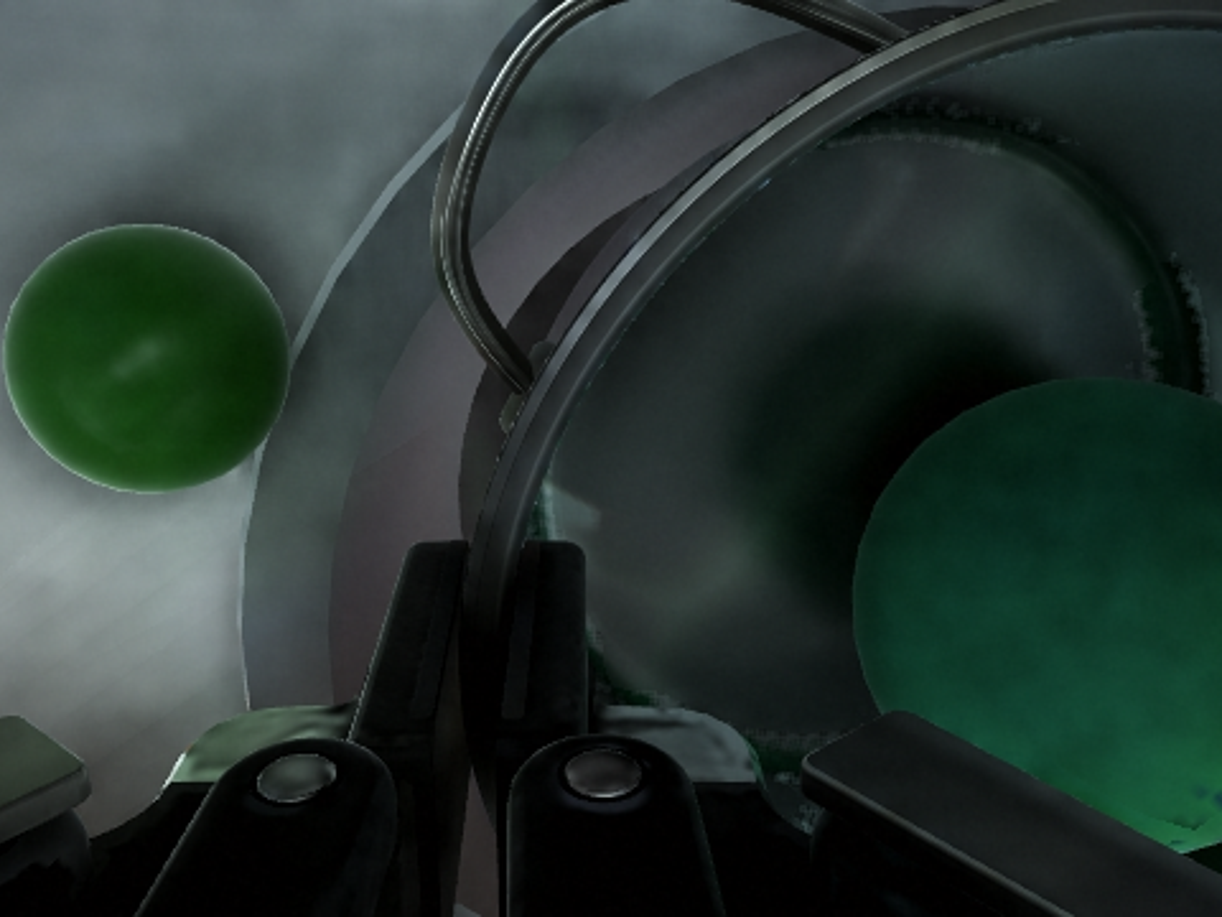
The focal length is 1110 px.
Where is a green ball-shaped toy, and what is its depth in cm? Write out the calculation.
Location: (159, 352)
Opposite edges: (146, 224), (146, 493)
Span in pixels = 493 - 224 = 269 px
Physical span ≈ 2.7 cm
Depth = focal length * physical span / span in pixels = 1110 * 2.7 / 269 = 11.1 cm
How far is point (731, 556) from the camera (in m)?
0.160
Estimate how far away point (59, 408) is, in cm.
10.4
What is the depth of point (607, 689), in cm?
16.1
